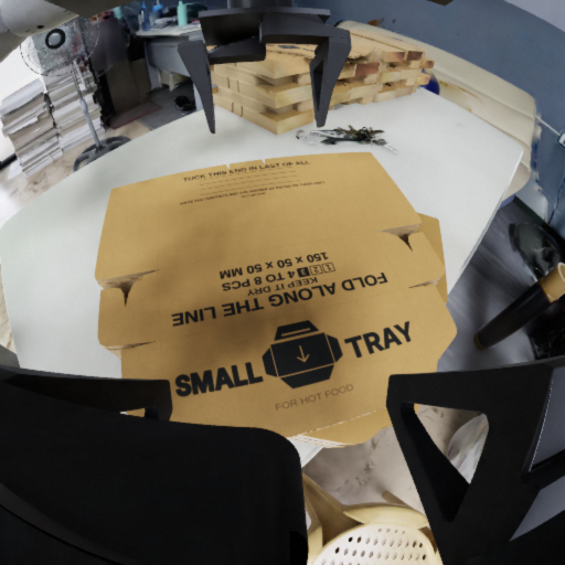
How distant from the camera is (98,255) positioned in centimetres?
18.5

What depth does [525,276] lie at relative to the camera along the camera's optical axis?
1.295 m

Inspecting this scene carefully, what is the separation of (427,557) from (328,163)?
2.323 ft

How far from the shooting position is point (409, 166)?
0.465m

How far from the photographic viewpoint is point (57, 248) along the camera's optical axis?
33.5 centimetres

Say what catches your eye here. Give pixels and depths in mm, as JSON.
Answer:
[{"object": "cardboard tube", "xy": [502, 326], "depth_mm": 895}]

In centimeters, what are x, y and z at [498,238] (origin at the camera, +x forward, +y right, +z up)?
(143.8, 132.8, 26.8)

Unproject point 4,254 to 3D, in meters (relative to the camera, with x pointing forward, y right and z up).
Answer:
(0.327, -0.463, 0.047)

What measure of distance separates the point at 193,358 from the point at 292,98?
1.566ft

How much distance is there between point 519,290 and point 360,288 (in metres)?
1.645

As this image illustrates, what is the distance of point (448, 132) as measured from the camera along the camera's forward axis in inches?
22.65

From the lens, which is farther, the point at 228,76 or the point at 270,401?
the point at 228,76

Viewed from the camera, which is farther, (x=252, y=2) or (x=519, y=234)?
(x=519, y=234)

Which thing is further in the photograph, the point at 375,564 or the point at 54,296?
the point at 375,564

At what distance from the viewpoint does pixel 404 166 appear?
0.463 m

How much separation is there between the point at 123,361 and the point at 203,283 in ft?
0.226

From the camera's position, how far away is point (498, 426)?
0.044 m

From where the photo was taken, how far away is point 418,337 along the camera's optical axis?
161 mm
